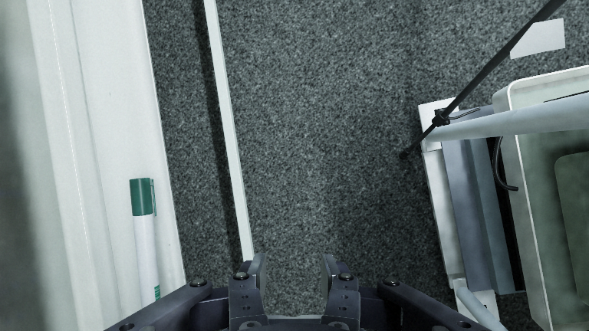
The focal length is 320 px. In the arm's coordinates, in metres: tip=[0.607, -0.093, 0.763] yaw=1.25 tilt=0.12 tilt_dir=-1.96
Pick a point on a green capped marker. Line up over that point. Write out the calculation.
Green capped marker: at (149, 279)
Going straight down, the gripper lands at: (325, 180)
Error right in the picture ≈ -0.140 m
Error up in the picture ≈ -0.041 m
Picture right, in the arm's axes = (cos(yaw), sin(yaw)) = (cos(1.25), sin(1.25)) = (0.315, 0.949)
Picture up, in the arm's axes = (-sin(yaw), cos(yaw)) = (-0.949, 0.315)
Move = error right × picture right + error up × picture up = -0.140 × (0.315, 0.949) + (-0.041) × (-0.949, 0.315) = (-0.005, -0.146) m
New position = tip + move = (0.607, -0.093) + (-0.005, -0.146) = (0.602, -0.239) m
Distance to move = √((-0.005)² + (-0.146)²) = 0.146 m
Lined up to begin with (within 0.02 m)? 0.146 ≥ 0.02, so no
